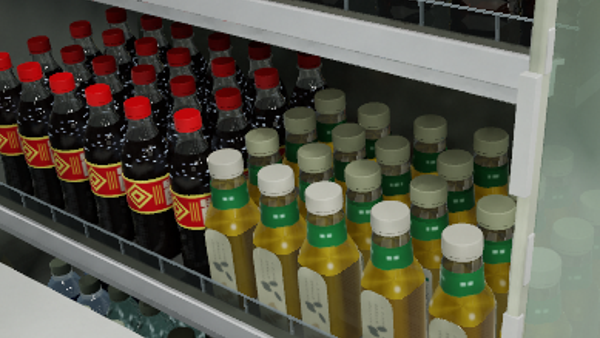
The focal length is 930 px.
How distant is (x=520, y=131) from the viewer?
595mm

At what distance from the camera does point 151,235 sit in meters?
1.135

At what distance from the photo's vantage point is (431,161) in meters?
1.042

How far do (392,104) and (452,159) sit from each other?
1.016ft

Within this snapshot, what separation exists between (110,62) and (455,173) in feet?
1.627

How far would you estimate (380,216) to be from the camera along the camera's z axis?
872 millimetres

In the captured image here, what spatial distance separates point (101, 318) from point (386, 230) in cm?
30.3

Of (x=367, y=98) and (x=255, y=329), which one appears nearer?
(x=255, y=329)

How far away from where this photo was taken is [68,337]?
35.77 inches

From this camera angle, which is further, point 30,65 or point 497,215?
point 30,65

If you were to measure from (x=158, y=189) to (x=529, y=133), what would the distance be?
60.5 centimetres

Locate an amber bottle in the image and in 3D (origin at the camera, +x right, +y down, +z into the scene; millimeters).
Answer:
[457,307], at (145, 128, 845)

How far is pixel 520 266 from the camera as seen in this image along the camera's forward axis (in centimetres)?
64.1

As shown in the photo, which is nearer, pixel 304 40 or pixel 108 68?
pixel 304 40

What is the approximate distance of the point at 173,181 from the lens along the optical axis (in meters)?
1.060

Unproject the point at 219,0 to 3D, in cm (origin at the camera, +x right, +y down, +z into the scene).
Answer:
(-7.8, -16.4, 91.0)

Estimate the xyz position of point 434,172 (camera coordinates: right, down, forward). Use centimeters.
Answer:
(15.3, 0.3, 104.8)

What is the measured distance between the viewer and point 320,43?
33.37 inches
